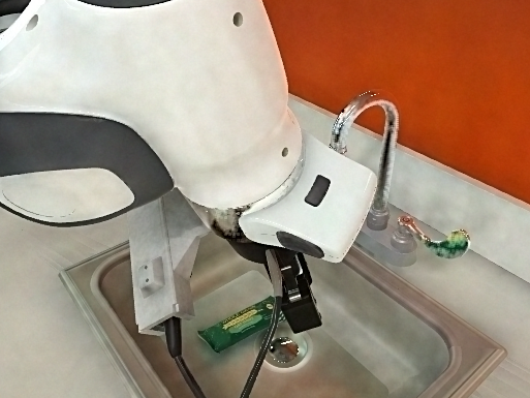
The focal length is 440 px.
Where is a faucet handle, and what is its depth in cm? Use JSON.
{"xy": [454, 246], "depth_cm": 53.1}
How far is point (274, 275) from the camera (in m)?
0.296
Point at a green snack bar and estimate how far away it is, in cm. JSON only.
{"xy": [238, 330], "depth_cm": 64.7}
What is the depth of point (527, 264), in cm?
59.1
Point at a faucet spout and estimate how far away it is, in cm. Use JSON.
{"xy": [341, 125], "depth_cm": 50.4}
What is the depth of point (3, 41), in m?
0.194
